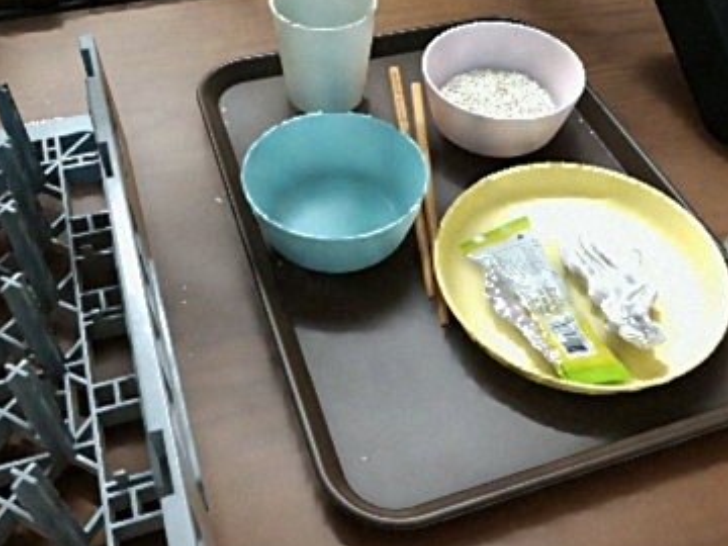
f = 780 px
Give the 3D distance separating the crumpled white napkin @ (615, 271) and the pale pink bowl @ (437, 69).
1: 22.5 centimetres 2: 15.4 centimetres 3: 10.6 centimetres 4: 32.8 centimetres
1
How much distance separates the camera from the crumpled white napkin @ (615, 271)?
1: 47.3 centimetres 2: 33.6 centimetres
1
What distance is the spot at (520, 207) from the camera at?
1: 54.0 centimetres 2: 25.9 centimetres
1
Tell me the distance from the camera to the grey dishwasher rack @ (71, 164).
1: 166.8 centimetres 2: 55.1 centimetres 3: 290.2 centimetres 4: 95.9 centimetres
2
